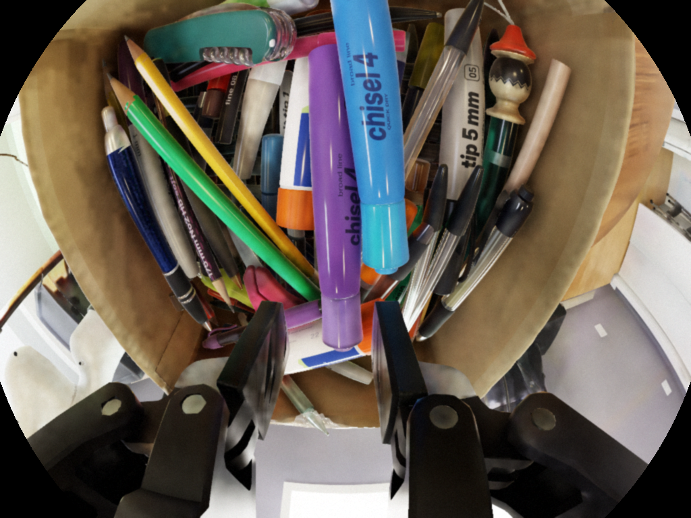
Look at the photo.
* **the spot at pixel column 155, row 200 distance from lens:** 9 cm.
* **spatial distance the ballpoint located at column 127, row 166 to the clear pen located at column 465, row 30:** 14 cm.
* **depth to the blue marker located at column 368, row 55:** 5 cm.
